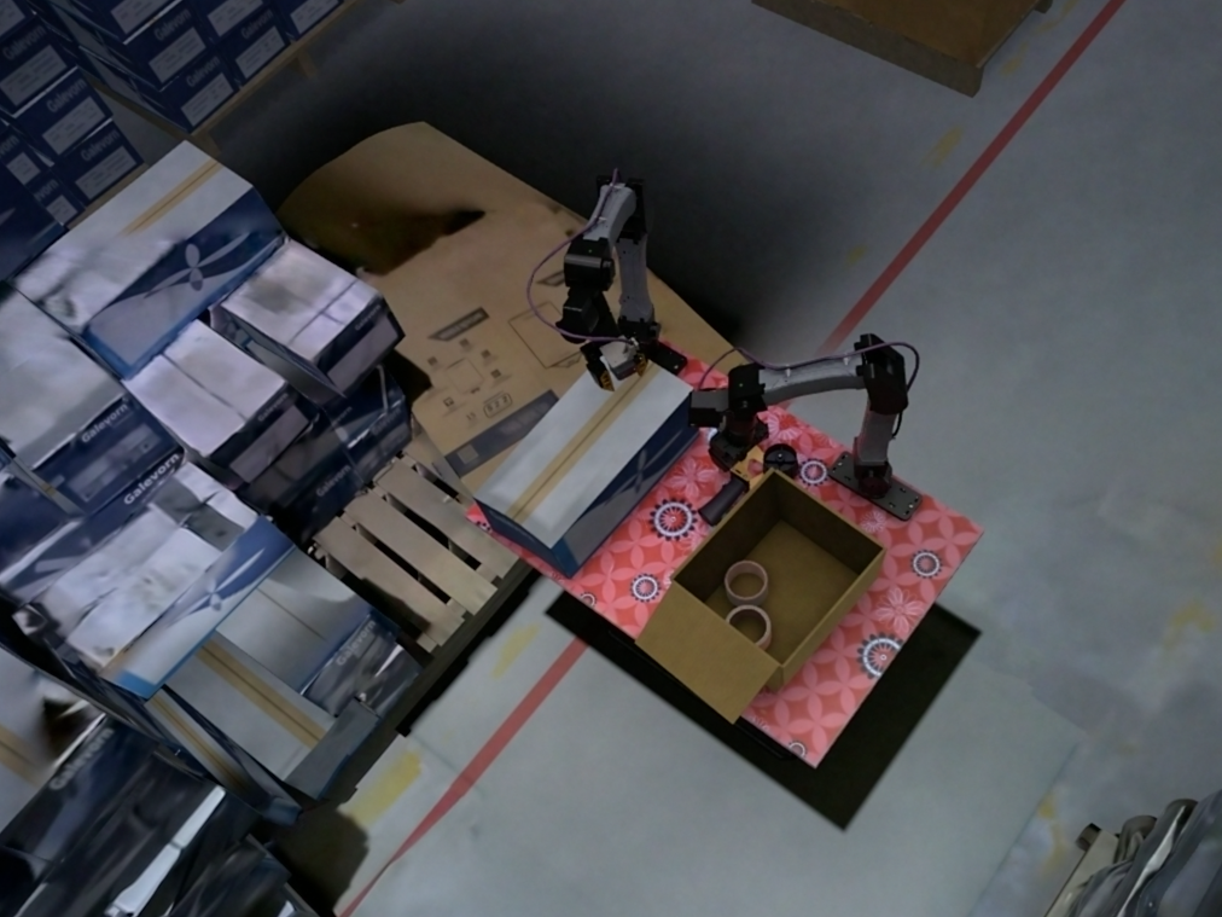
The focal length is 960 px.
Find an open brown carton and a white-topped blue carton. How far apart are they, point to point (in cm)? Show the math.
Open brown carton: pixel (779, 530), depth ≈ 201.0 cm
White-topped blue carton: pixel (275, 309), depth ≈ 246.5 cm
Difference across the image ≈ 138.1 cm
Depth difference = 246.5 - 201.0 = 45.5 cm
Straight-line distance = √(difference across the image² + depth difference²) = √(138.1² + 45.5²) = 145.4 cm
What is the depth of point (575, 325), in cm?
169.8
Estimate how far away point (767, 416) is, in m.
2.13
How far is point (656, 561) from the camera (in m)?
2.01
